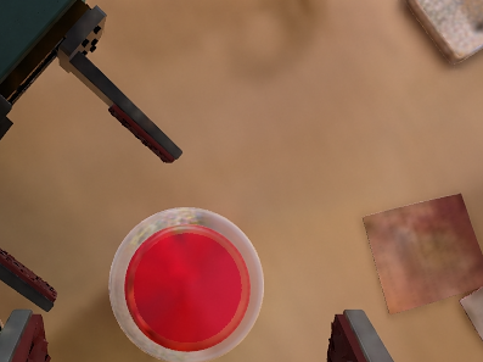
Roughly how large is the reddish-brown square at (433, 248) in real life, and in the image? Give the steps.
Physical size ~ 7.4 cm
Edge pixels: (376, 265), (475, 237)
Size in pixels = sqrt((475 - 376)**2 + (265 - 237)**2) = 103 px
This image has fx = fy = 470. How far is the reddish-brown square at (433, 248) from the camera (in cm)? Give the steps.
Distance from the camera = focal length * physical size / size in pixels = 470 * 7.4 / 103 = 33.8 cm
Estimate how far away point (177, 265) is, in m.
0.15
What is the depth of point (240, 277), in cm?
14.6
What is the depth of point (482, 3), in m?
0.34
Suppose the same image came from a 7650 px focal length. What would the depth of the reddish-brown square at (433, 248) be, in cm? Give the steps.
Distance from the camera = focal length * physical size / size in pixels = 7650 * 7.4 / 103 = 549.6 cm
